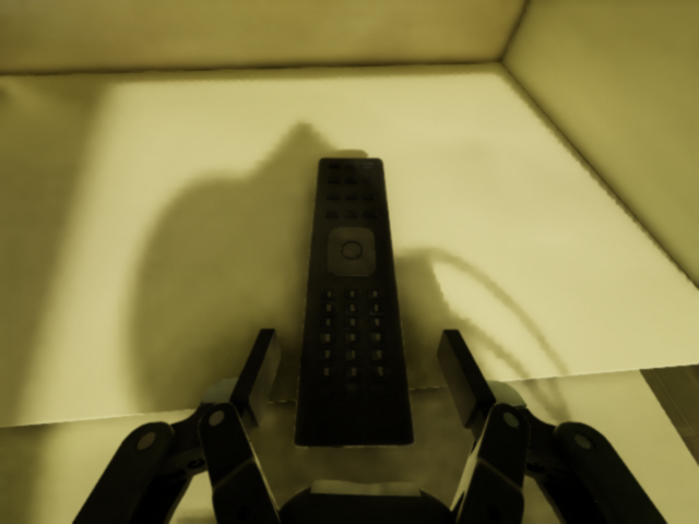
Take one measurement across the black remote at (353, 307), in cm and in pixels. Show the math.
Actual size ≈ 17.7 cm
Edges: (353, 157), (353, 447)
Apparent size = 447 - 157 = 290 px
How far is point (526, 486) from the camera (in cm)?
12.0
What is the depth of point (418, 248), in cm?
17.5
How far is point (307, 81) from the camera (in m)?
0.298
